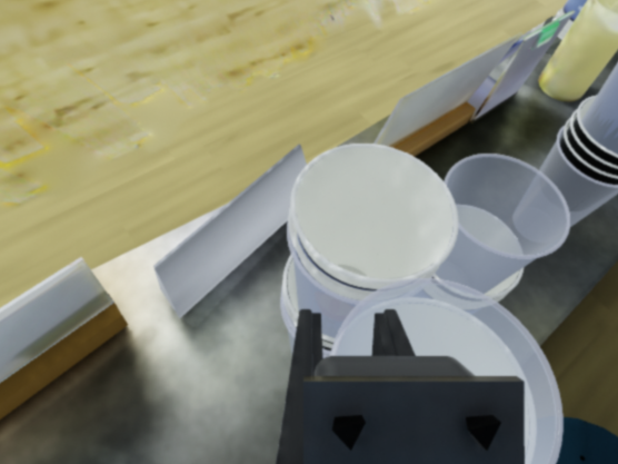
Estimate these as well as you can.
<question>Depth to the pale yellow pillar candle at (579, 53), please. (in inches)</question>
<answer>25.8</answer>
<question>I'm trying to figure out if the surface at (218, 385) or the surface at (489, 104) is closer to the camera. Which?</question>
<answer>surface at (218, 385)</answer>
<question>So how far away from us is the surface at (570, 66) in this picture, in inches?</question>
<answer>26.5</answer>
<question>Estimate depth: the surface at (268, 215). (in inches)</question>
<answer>20.4</answer>
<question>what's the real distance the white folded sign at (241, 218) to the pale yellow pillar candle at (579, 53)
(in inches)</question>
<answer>21.7</answer>
